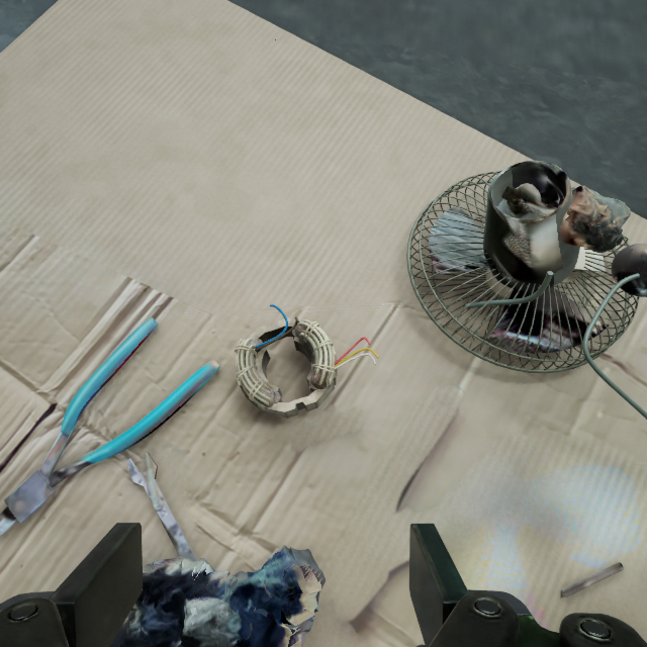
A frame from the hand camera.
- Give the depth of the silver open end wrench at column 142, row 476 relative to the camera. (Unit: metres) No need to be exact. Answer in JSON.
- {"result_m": 0.47}
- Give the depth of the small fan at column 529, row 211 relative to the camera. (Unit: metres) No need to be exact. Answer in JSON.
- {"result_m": 0.43}
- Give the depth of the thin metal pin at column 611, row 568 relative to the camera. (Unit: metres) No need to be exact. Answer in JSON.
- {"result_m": 0.46}
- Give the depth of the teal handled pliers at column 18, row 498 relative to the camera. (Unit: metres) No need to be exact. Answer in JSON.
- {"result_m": 0.46}
